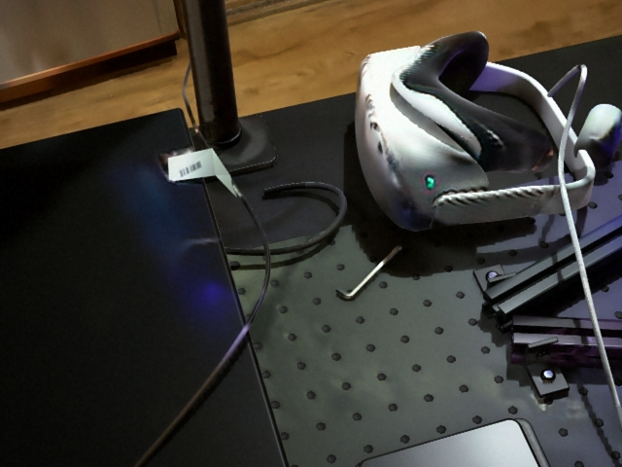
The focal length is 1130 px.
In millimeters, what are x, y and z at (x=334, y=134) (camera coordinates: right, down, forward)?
(20, -83, 953)

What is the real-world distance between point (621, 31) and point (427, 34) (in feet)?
1.324

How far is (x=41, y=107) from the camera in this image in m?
2.279

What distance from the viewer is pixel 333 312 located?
0.819 metres

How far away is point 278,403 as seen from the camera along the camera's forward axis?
77.3 centimetres

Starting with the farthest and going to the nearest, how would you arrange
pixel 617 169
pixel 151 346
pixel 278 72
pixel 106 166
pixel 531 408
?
1. pixel 278 72
2. pixel 617 169
3. pixel 106 166
4. pixel 531 408
5. pixel 151 346

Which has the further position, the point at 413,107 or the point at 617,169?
the point at 617,169

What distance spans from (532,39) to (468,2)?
6.88 inches

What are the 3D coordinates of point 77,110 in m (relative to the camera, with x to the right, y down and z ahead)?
(-0.470, -0.247, 2.269)

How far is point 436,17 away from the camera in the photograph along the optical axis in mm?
2404

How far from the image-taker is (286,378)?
30.89 inches

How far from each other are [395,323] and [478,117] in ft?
0.526

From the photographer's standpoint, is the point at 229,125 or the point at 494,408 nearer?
the point at 494,408

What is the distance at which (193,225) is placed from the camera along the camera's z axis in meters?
0.775

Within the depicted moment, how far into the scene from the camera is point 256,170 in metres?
0.931

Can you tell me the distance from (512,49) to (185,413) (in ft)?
5.896

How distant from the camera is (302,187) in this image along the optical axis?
0.906m
